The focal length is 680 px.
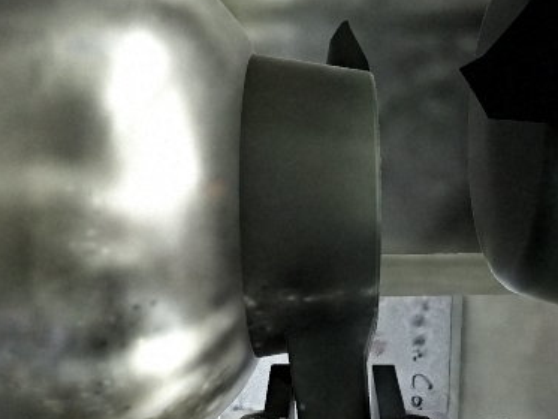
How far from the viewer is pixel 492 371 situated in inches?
28.37

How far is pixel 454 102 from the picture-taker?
358 mm

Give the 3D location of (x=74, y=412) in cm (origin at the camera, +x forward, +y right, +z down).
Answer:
(17.3, -5.1, 5.1)

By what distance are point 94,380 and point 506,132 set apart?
15.9 centimetres

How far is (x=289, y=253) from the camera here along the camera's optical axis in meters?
0.186

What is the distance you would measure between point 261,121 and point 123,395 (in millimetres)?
81

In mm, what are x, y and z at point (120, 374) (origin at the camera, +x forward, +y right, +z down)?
(168, -39, 41)

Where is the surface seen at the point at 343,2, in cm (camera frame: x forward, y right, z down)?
(35.3, 3.4, -10.7)

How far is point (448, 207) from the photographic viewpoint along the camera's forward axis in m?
0.368

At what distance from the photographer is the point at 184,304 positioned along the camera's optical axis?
170mm

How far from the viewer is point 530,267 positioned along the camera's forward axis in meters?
0.222

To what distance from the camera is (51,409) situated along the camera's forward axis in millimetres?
172

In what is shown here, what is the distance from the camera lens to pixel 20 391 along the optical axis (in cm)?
16.9

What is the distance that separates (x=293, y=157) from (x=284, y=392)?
65 millimetres

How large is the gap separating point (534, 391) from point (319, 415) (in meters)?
0.618

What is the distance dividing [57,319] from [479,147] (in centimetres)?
18.6

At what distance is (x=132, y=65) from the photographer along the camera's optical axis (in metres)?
0.167
